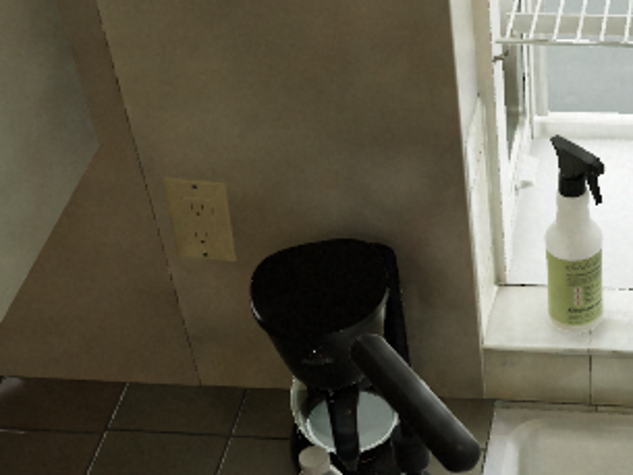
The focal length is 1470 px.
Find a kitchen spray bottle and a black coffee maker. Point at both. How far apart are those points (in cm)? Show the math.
Kitchen spray bottle: at (571, 254), depth ≈ 164.9 cm
Black coffee maker: at (339, 285), depth ≈ 155.2 cm
Difference across the image ≈ 25.1 cm
Depth difference = 164.9 - 155.2 = 9.7 cm
Total distance = √(difference across the image² + depth difference²) = √(25.1² + 9.7²) = 26.9 cm
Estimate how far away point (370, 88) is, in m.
1.496
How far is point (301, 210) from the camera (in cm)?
161.7
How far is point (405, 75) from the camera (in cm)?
148.1
